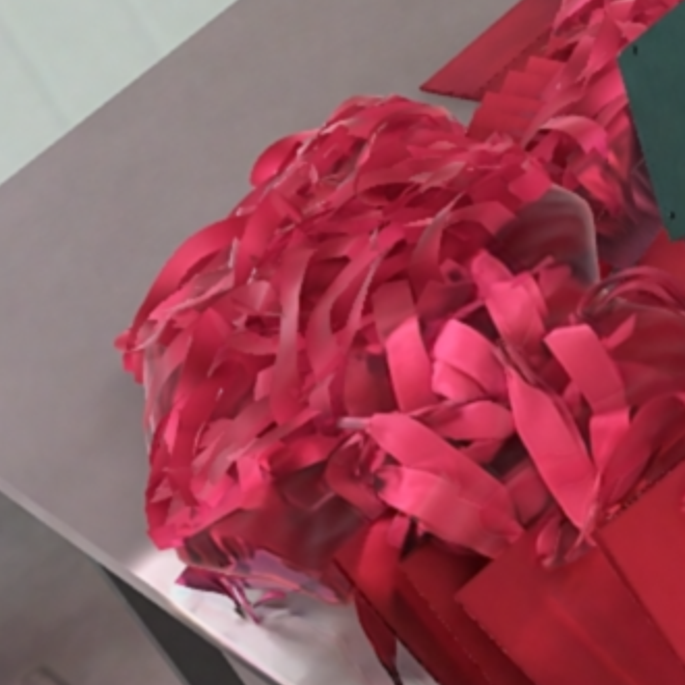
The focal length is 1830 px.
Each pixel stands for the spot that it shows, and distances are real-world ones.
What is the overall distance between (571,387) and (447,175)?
229 mm

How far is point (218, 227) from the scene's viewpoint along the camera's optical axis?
1152mm

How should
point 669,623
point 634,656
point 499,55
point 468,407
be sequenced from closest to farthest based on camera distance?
point 669,623
point 634,656
point 468,407
point 499,55

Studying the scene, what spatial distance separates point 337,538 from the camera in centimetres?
83.9

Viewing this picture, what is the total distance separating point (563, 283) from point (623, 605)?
7.48 inches

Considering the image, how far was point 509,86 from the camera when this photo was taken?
1.16 metres

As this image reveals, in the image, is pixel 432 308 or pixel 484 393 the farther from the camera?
pixel 432 308

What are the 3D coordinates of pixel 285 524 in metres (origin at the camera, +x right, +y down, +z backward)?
(-0.028, 0.087, -0.883)

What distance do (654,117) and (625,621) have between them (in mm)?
220

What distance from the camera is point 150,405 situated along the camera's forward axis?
3.517 ft

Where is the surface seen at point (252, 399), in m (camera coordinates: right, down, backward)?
(-0.048, 0.030, -0.977)

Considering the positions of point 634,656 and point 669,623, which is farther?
point 634,656

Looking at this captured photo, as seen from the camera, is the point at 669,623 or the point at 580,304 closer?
the point at 669,623

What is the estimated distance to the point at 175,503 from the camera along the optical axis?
0.98 meters

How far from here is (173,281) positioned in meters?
1.16

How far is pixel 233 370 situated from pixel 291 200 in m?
0.16

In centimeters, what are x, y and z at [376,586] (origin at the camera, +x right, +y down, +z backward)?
(1.5, 10.6, -79.0)

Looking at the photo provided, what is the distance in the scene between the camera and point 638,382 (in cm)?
79.0

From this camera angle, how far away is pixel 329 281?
1.02 meters

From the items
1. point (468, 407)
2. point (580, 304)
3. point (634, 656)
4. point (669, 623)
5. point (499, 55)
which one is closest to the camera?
point (669, 623)

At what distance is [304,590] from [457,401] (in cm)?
13.8

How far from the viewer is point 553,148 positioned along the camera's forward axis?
1.07 m

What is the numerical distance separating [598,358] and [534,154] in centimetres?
29.9
